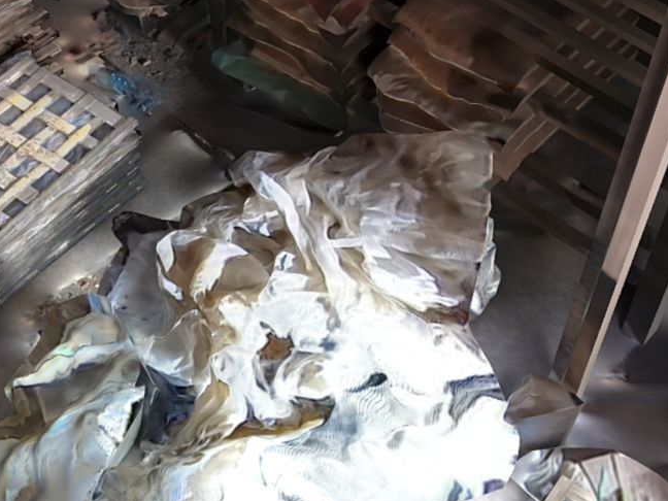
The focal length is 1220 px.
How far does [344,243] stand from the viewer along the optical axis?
244.3 cm

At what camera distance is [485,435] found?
2341 mm

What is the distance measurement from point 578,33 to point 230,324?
2.873 feet

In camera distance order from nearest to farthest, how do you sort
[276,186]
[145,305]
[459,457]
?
1. [459,457]
2. [276,186]
3. [145,305]

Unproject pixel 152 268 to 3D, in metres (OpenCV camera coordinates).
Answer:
(-0.395, 0.040, 2.711)

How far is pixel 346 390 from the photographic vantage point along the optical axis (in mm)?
2363

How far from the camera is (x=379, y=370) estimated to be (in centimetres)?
238.4

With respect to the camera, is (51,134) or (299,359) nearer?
(299,359)

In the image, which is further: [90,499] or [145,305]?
[145,305]

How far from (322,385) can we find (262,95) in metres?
0.918

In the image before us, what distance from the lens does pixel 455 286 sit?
7.943ft

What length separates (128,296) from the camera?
267.0 centimetres

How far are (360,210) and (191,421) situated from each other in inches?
20.98

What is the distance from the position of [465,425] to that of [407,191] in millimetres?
481

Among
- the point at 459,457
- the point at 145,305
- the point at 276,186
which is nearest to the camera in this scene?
the point at 459,457

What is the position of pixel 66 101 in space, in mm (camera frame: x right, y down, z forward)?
(-589, -330, 2784)

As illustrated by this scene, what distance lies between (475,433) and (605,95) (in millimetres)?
695

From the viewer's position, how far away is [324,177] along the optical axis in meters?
2.495

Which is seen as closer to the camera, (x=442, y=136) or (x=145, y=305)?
(x=442, y=136)

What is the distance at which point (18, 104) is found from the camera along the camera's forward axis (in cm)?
276.0

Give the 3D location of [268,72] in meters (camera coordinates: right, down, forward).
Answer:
(-0.146, -0.402, 2.794)

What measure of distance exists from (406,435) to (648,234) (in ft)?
2.116

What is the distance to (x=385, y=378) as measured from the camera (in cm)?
238.1
